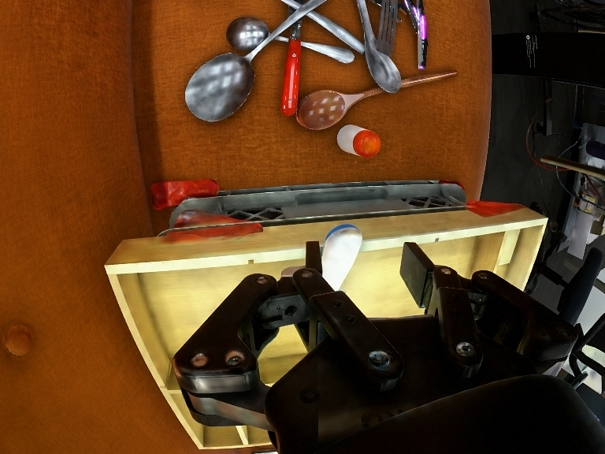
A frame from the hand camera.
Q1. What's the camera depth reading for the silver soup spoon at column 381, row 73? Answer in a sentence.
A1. The distance between the lens and the silver soup spoon at column 381, row 73 is 29.6 cm.

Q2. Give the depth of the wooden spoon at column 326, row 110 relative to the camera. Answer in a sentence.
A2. The wooden spoon at column 326, row 110 sits 30.6 cm from the camera.

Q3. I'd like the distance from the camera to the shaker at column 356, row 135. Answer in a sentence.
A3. In this image, the depth of the shaker at column 356, row 135 is roughly 28.0 cm.

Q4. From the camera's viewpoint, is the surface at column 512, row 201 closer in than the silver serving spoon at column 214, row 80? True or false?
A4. false

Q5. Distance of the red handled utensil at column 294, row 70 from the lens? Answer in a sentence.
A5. The z-distance from the camera to the red handled utensil at column 294, row 70 is 26.9 cm.

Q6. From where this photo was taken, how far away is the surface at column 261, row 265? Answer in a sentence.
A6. The surface at column 261, row 265 is at a depth of 23.5 cm.

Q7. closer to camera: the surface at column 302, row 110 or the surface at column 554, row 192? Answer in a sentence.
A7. Depth-wise, of the surface at column 302, row 110 and the surface at column 554, row 192, the nearer is the surface at column 302, row 110.

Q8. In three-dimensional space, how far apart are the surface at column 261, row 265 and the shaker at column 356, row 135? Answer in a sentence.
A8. The vector from the surface at column 261, row 265 to the shaker at column 356, row 135 has a length of 16.0 cm.

